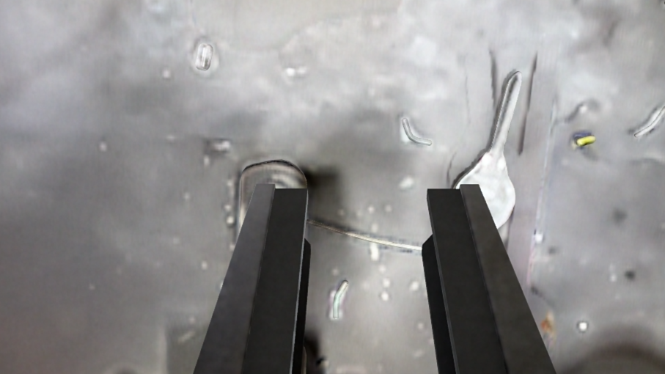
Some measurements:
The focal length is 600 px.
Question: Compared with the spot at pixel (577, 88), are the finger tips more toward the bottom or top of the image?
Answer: Bottom

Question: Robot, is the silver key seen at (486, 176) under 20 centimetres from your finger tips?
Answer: Yes

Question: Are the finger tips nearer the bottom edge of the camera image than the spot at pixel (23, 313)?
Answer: No

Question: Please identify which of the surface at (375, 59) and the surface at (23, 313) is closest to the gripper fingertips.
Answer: surface at (375, 59)

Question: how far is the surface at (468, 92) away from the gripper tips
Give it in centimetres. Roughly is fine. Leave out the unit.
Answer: 7

